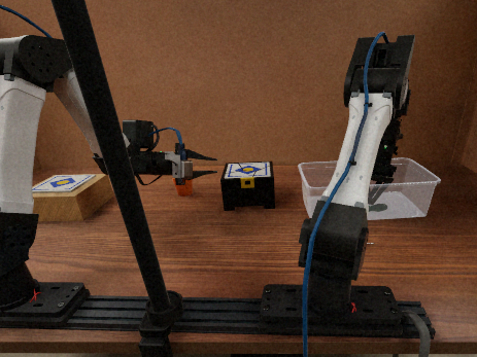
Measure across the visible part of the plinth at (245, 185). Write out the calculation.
Physical size ≈ 13.5 cm
Edges: (221, 187), (273, 184)
Size in the image = √((273 − 221)² + (187 − 184)²) = 52 px
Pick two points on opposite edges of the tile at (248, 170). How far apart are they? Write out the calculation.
Physical size ≈ 11.9 cm
Edges: (226, 170), (269, 170)
Size in the image = 269 − 226 = 43 px
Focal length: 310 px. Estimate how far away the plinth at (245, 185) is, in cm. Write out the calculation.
Distance from the camera = focal length × physical size / size in the image = 310 × 13.5 / 52 = 80.5 cm
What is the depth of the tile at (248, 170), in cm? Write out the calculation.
Distance from the camera = focal length × physical size / size in the image = 310 × 11.9 / 43 = 85.8 cm
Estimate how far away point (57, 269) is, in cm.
62.9
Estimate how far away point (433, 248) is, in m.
0.649
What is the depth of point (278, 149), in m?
1.138
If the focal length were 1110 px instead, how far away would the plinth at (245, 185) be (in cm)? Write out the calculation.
Distance from the camera = focal length × physical size / size in the image = 1110 × 13.5 / 52 = 288.2 cm
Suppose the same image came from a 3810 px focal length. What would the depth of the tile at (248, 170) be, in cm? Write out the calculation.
Distance from the camera = focal length × physical size / size in the image = 3810 × 11.9 / 43 = 1054.4 cm
